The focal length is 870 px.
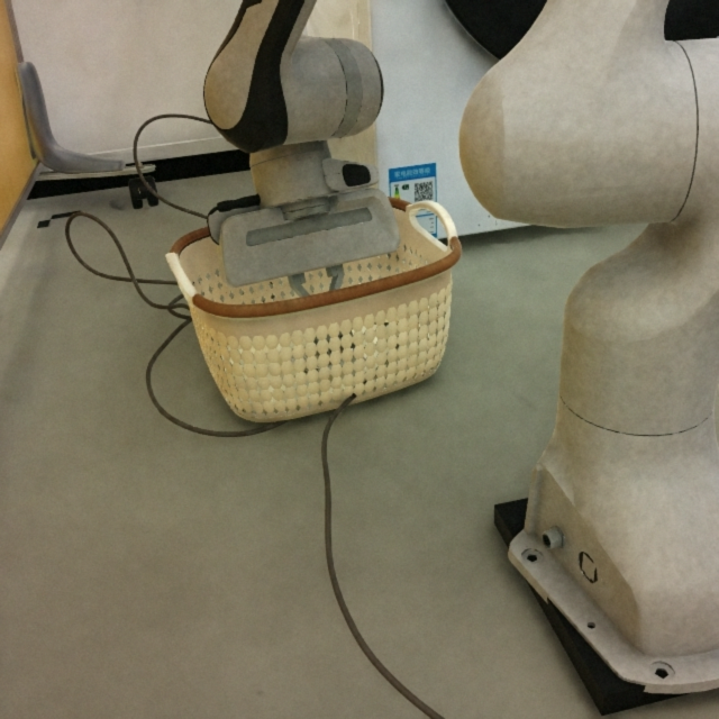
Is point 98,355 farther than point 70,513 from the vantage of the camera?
Yes

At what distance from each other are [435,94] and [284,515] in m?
0.61

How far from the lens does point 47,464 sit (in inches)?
34.61

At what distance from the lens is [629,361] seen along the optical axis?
57.4cm

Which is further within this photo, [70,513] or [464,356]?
[464,356]

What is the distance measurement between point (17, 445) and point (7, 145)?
0.59 m

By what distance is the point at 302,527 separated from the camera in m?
0.78

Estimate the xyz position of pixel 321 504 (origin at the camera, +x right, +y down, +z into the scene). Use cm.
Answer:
(-3.4, 13.3, 79.9)

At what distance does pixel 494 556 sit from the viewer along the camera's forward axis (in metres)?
0.73

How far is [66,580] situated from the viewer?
0.74m

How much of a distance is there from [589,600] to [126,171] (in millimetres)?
1108

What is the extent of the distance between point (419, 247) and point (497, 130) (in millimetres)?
497

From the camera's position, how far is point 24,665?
2.168 ft

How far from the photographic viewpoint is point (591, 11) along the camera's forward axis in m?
0.49

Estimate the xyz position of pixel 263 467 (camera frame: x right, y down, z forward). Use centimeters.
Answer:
(-9.4, 10.6, 85.2)

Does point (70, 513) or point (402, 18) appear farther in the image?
point (402, 18)

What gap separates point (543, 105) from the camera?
50.0 cm

